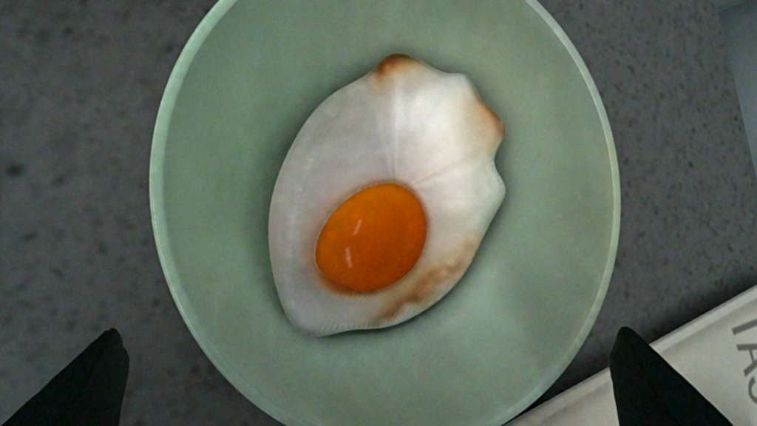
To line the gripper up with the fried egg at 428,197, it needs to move 2 cm to the right.
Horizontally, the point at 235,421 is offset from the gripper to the left.
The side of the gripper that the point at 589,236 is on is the right.
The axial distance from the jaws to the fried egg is 9 cm.
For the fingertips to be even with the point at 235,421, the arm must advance 5 cm.
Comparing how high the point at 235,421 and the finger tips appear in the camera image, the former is lower.
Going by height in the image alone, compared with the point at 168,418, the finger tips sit higher.
